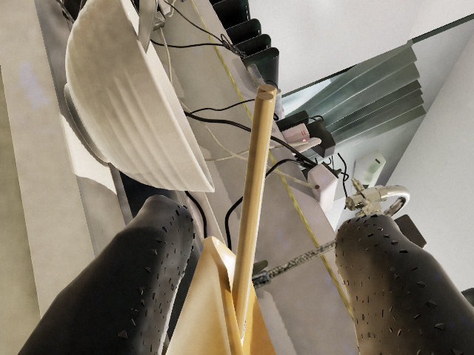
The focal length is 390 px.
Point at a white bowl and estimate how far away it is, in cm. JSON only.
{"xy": [98, 95], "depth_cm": 22.4}
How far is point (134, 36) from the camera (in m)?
0.206
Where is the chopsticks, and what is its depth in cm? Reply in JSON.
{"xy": [261, 146], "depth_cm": 10.7}
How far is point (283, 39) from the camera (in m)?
1.607
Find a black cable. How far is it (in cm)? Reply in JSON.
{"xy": [234, 207], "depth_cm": 73.0}
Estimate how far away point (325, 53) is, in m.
1.798
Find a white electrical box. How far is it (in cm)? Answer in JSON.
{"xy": [322, 177], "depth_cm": 78.1}
